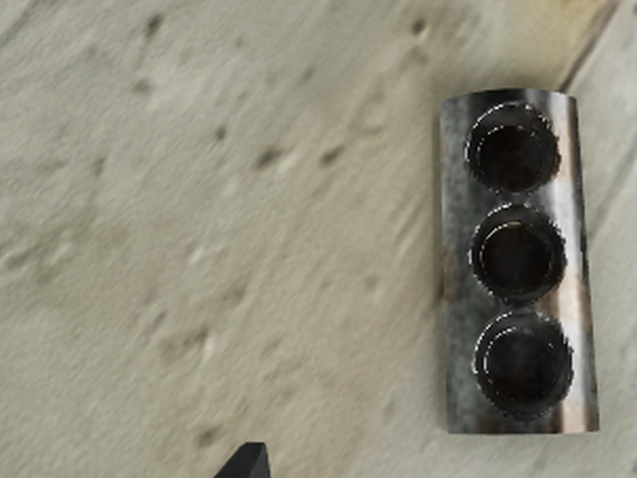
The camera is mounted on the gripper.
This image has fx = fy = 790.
| the metal block end-to-end length | 7.4 centimetres |
| the metal block grip opening | 3.2 centimetres |
